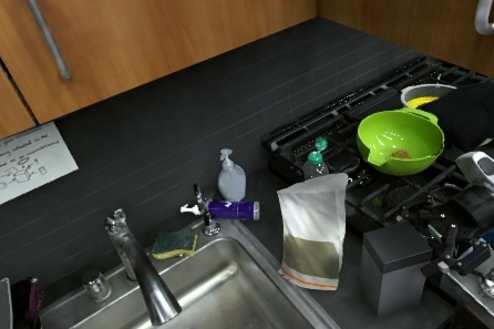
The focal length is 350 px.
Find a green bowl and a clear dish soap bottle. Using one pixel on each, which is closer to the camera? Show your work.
Green bowl: pixel (424, 145), depth ≈ 84.7 cm
Clear dish soap bottle: pixel (310, 166), depth ≈ 74.8 cm
Depths: 74.8 < 84.7
Closer to the camera: clear dish soap bottle
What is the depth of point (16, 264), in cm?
79.6
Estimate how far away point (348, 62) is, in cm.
111.4
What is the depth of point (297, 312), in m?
0.710
